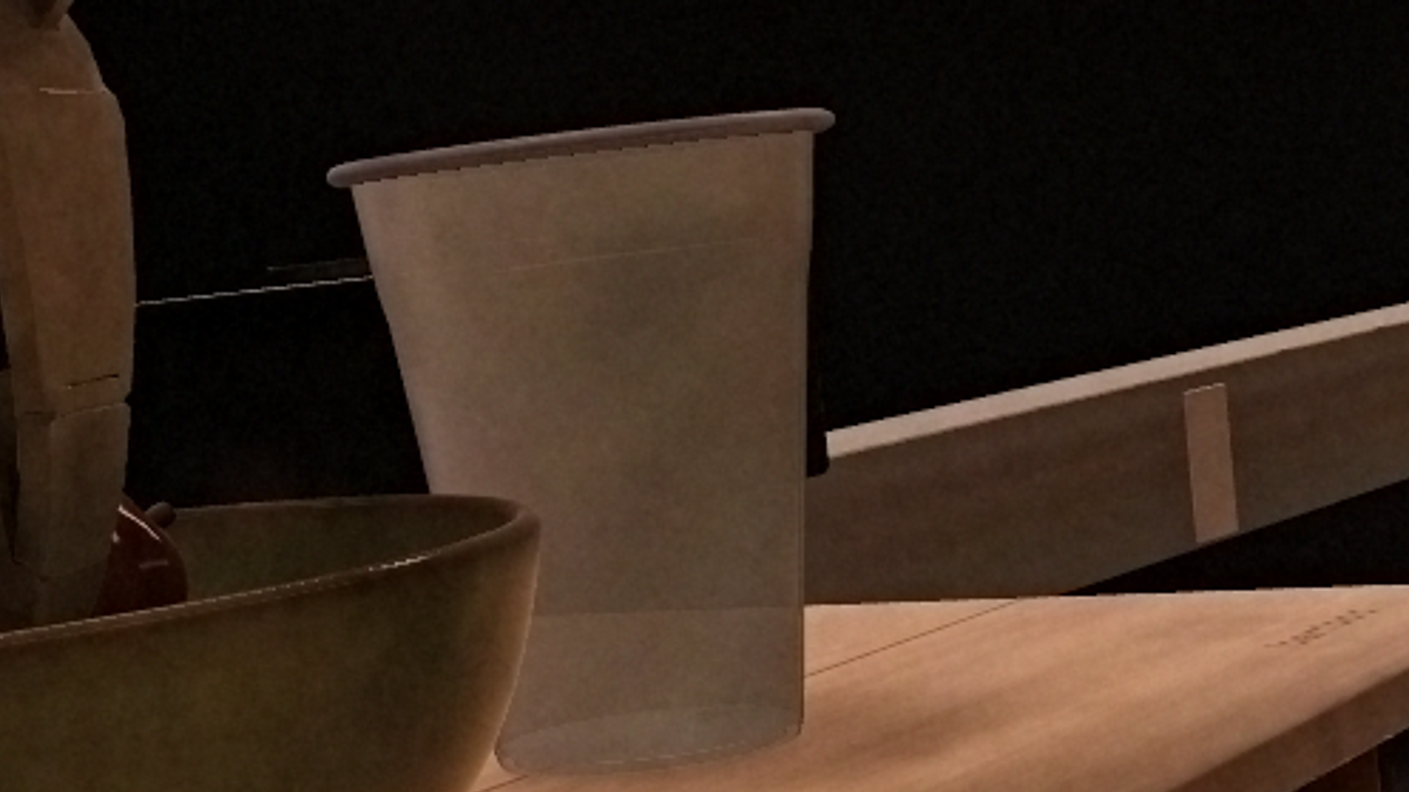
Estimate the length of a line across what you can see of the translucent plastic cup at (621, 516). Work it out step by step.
True size ≈ 12.7 cm
Edges: (579, 130), (650, 771)
Size in the image = √((650 − 579)² + (771 − 130)²) = 645 px
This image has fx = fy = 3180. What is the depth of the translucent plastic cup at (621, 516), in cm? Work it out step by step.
Depth = focal length × true size ÷ size in the image = 3180 × 12.7 ÷ 645 = 62.6 cm
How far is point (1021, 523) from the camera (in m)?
1.829
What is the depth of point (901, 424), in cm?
182.9
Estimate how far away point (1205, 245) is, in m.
2.388
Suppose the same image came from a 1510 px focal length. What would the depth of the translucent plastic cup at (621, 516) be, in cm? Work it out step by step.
Depth = focal length × true size ÷ size in the image = 1510 × 12.7 ÷ 645 = 29.7 cm
